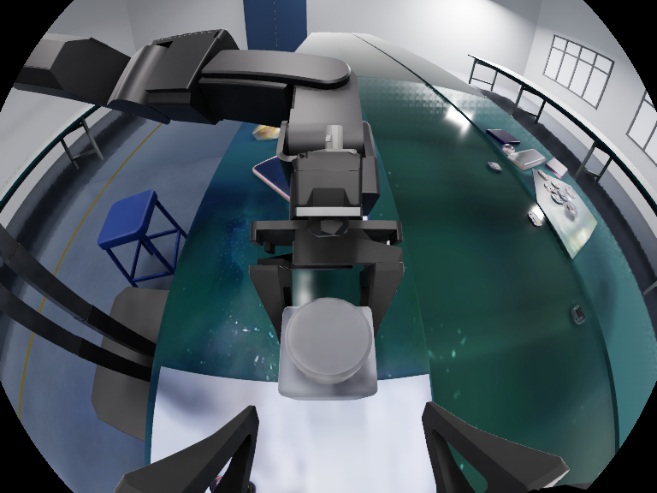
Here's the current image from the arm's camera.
* **the spot at [364, 466] depth along approach from the fingertips:** 5.3cm
* **the spot at [292, 413] depth along approach from the fingertips:** 9.9cm
* **the spot at [371, 163] depth along approach from the fingertips:** 9.2cm
* **the spot at [364, 466] lateral side relative to the gripper:** right
* **gripper-frame up/down to the spot at [371, 163]:** up: 12.9cm
* **the spot at [371, 163] horizontal side vs hand:** right
* **TCP vertical move in camera frame for the spot at [364, 466]:** down
